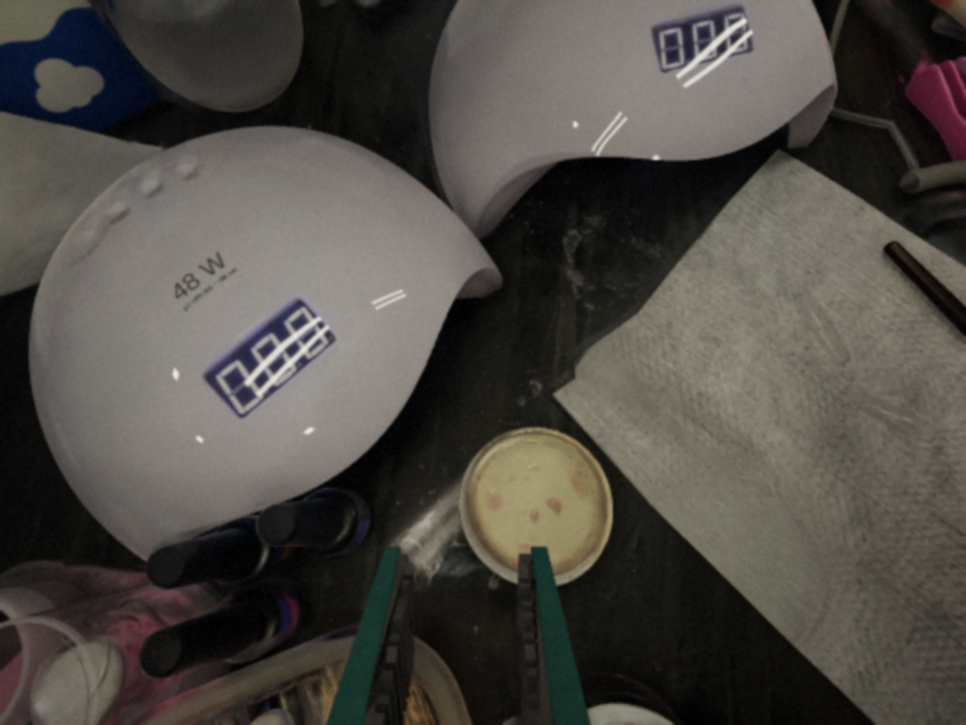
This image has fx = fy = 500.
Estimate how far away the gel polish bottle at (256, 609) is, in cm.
17.4
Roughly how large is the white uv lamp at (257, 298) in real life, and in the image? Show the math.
Actual span ~ 16.0 cm
Edge pixels: (70, 486), (393, 163)
Span in pixels = sqrt((393 - 70)**2 + (486 - 163)**2) = 457 px
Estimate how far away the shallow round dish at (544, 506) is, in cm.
20.5
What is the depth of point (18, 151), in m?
0.238
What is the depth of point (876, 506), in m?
0.214
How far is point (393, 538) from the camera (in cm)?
21.5
